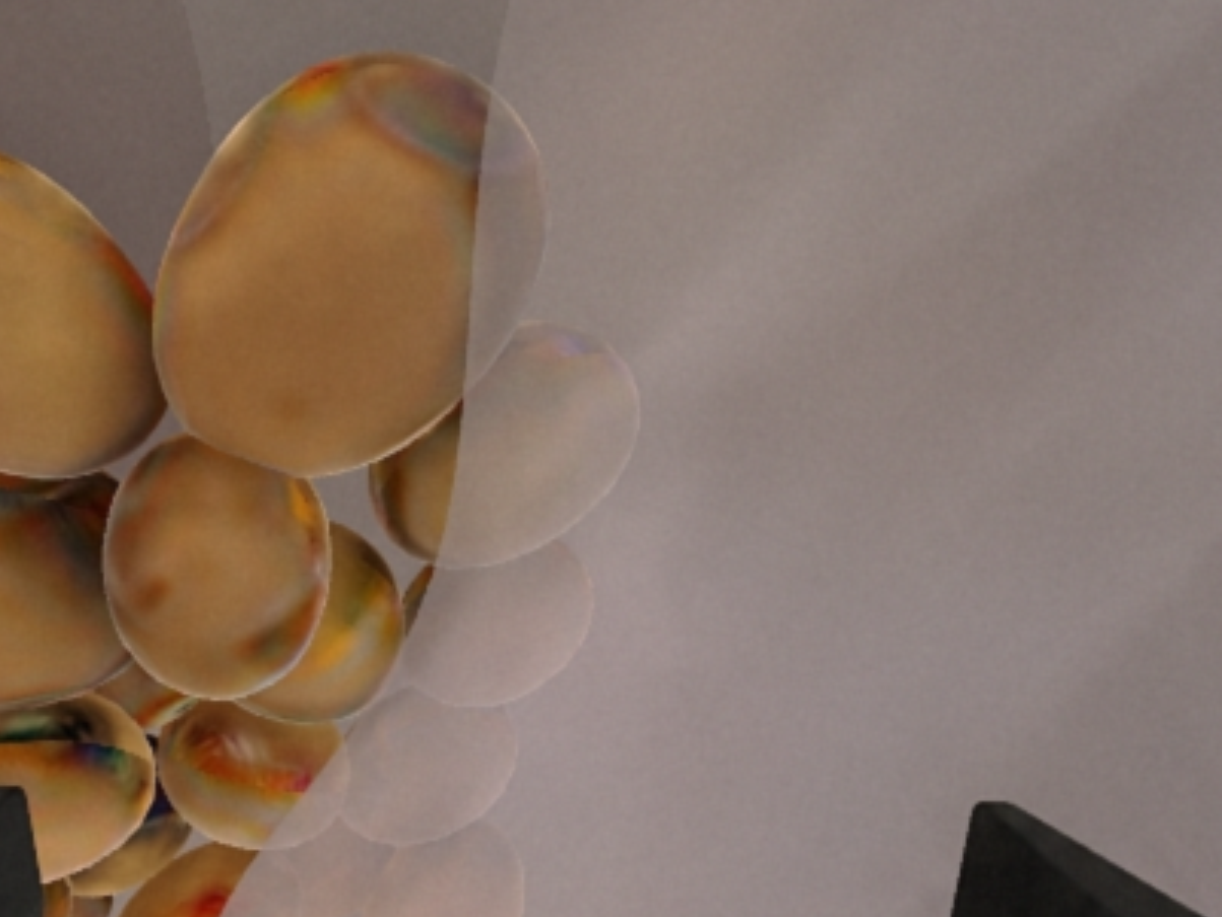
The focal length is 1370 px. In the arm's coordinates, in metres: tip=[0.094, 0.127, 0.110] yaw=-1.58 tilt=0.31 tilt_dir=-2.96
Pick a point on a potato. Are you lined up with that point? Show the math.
Potato: at (19, 290)
Where the gripper would land: (456, 175)
Offset right in the image ≈ -0.067 m
Offset up in the image ≈ -0.021 m
Image right, in the arm's axes = (cos(yaw), sin(yaw)) = (cos(-1.58), sin(-1.58)) = (-0.009, -1.000)
Image up, in the arm's axes = (-sin(yaw), cos(yaw)) = (1.000, -0.009)
Move = offset right * image right + offset up * image up = -0.067 * (-0.009, -1.000) + (-0.021) * (1.000, -0.009) = (-0.020, 0.067) m
New position = tip + move = (0.094, 0.127) + (-0.020, 0.067) = (0.074, 0.194) m
Distance to move = sqrt((-0.020)^2 + 0.067^2) = 0.070 m
Lined up (within 0.02 m)? 0.070 >= 0.02, so no
